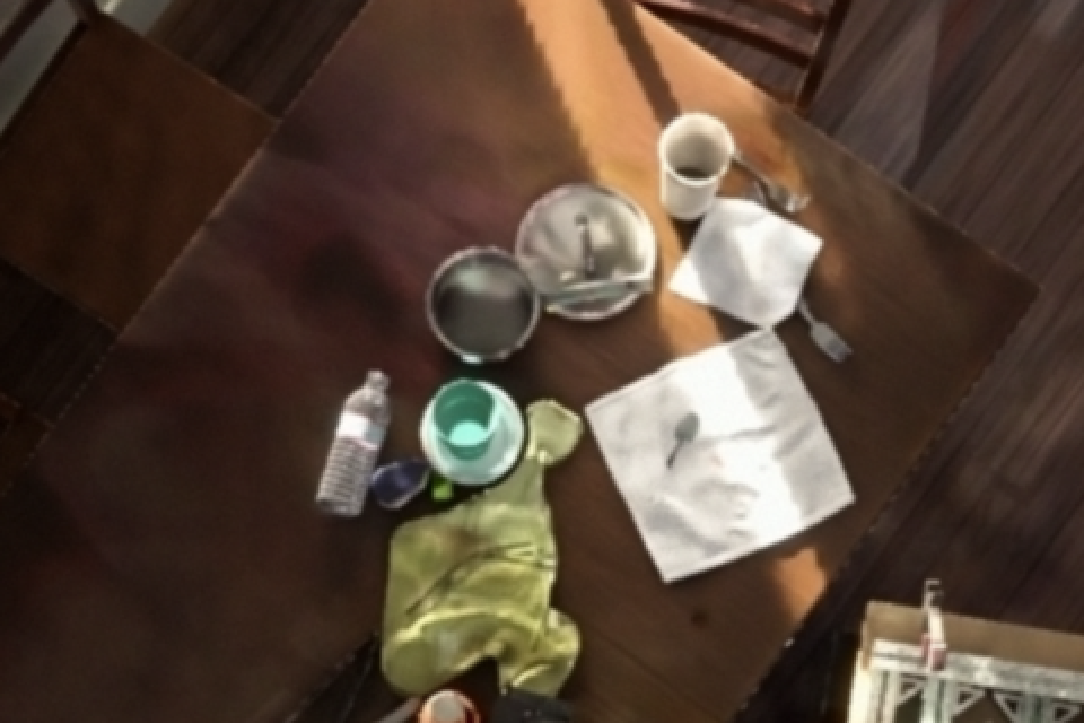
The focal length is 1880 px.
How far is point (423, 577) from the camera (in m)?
2.509
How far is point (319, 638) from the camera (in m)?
2.550
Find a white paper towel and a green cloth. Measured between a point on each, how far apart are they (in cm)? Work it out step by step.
White paper towel: pixel (753, 486), depth ~ 255.8 cm
Green cloth: pixel (506, 575), depth ~ 252.1 cm
Gap in the image plane ~ 35.5 cm
Depth gap = 255.8 - 252.1 = 3.7 cm
Distance = sqrt(gap in the image plane**2 + depth gap**2) = sqrt(35.5**2 + 3.7**2) = 35.7 cm
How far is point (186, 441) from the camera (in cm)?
258.2
